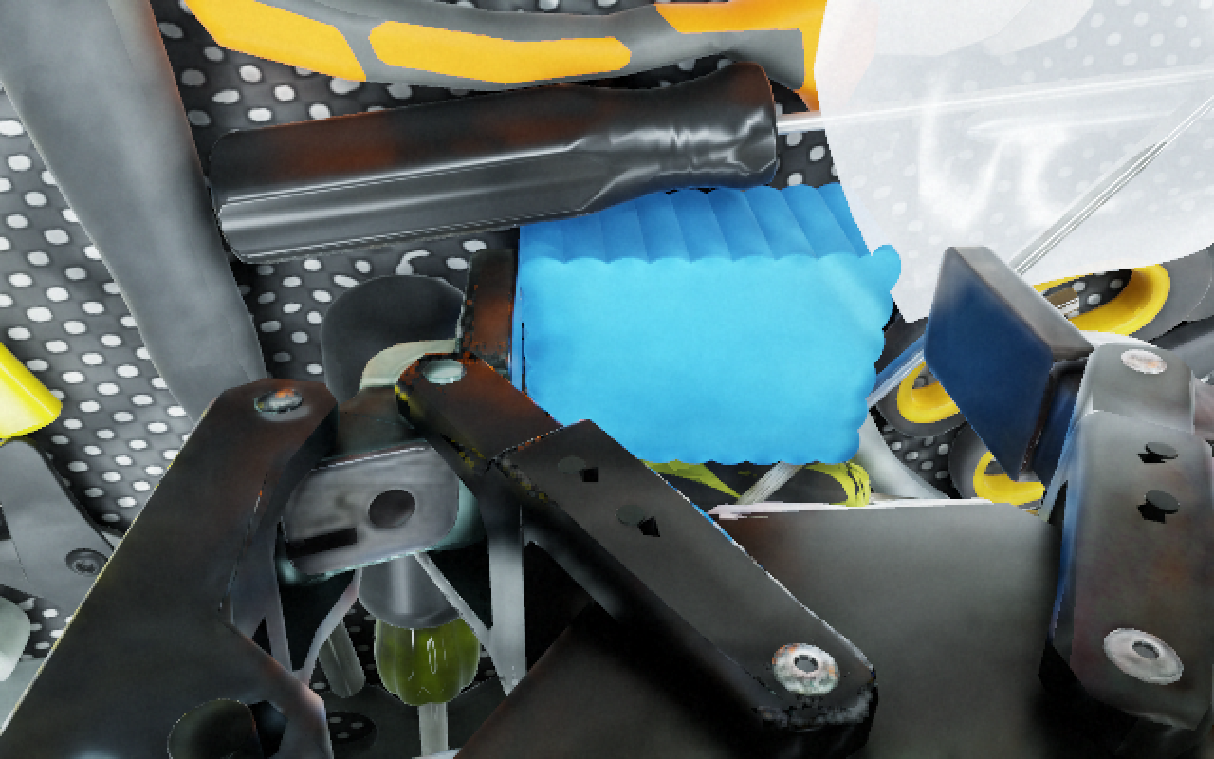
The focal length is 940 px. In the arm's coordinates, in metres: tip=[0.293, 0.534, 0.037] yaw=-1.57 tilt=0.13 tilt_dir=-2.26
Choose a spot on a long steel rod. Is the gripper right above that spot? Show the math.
Long steel rod: at (1038, 249)
Going straight down, the gripper lands at: (687, 225)
Gap right in the picture: about 0.059 m
Gap up in the picture: about 0.003 m
Picture right, in the arm's axes = (cos(yaw), sin(yaw)) = (cos(-1.57), sin(-1.57)) = (0.001, -1.000)
Picture up, in the arm's axes = (-sin(yaw), cos(yaw)) = (1.000, 0.001)
Move = gap right * picture right + gap up * picture up = 0.059 * (0.001, -1.000) + 0.003 * (1.000, 0.001) = (0.003, -0.059) m
New position = tip + move = (0.293, 0.534) + (0.003, -0.059) = (0.296, 0.475) m
Length of the move = sqrt(0.003^2 + (-0.059)^2) = 0.059 m
Lined up (within 0.02 m)? 0.059 >= 0.02, so no
